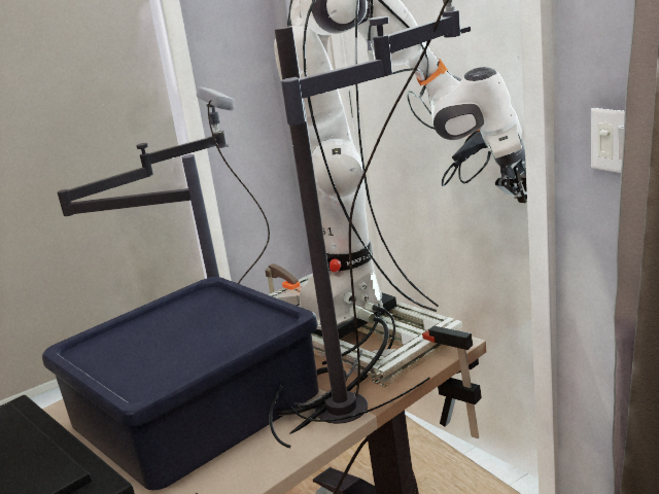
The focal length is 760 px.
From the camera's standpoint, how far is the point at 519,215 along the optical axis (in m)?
1.967

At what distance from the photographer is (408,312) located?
1730 millimetres

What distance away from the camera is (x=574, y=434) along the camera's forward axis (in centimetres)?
178.3

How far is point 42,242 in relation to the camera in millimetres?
2106

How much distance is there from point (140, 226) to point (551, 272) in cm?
120.8

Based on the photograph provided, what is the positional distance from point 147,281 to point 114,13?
78.3 centimetres

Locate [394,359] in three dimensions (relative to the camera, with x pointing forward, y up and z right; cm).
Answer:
(154.4, -23.0, 13.3)

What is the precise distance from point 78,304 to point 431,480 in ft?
3.908

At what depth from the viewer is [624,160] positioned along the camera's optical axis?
53.86 inches

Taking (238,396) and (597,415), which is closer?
(238,396)

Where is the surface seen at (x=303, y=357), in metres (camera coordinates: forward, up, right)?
(1.482, -0.216, -0.051)

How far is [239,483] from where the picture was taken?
51.46 inches

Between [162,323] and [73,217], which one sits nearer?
[162,323]

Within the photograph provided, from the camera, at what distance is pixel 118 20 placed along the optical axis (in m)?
2.056

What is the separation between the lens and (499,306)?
6.992ft

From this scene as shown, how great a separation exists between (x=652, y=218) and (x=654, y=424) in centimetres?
39.5

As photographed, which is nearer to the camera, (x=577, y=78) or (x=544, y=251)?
(x=577, y=78)
